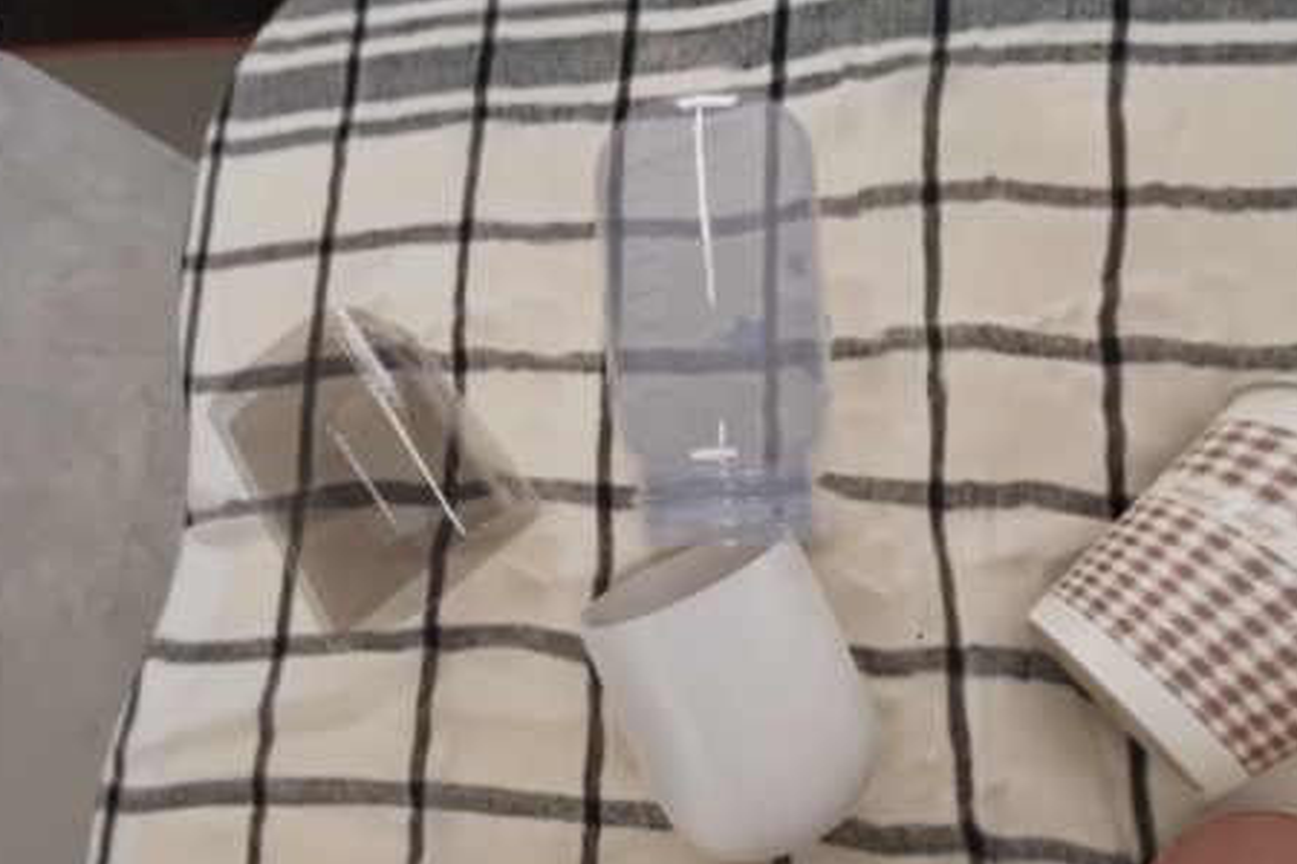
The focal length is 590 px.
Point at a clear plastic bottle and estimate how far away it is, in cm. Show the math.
Location: (712, 371)
Opposite edges: (698, 90), (733, 545)
Size in pixels = sqrt((733 - 698)^2 + (545 - 90)^2) = 456 px
Actual size: about 12.1 cm
Distance from the camera = focal length * actual size / size in pixels = 590 * 12.1 / 456 = 15.7 cm
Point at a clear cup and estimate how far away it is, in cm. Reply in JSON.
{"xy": [313, 432], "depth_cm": 17.0}
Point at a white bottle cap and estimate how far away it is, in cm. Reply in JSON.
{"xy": [778, 749], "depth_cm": 13.5}
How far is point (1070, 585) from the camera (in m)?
0.166
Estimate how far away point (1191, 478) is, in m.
0.158
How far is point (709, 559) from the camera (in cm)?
20.4
